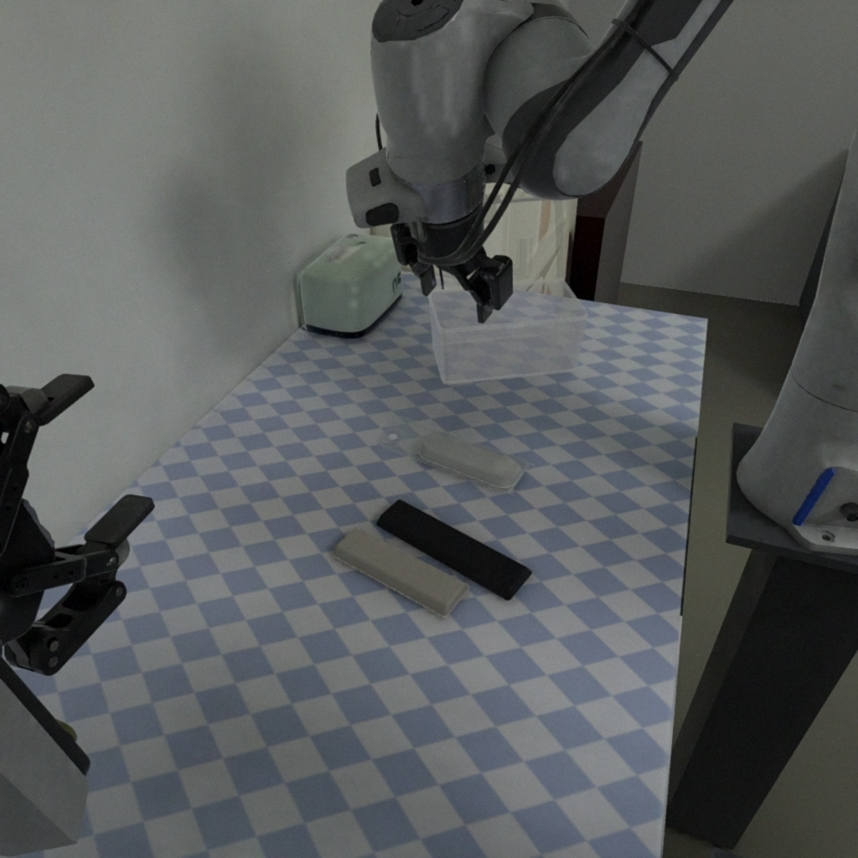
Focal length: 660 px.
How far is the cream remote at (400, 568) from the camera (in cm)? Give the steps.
Real size ≈ 3.9 cm
Opposite edges: (390, 588), (409, 554)
Size in the image = √((409 − 390)² + (588 − 554)²) = 39 px
Distance = focal length × real size ÷ size in the image = 660 × 3.9 ÷ 39 = 66.0 cm
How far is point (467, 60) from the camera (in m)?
0.491
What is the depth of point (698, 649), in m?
1.397
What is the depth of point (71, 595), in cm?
36.7
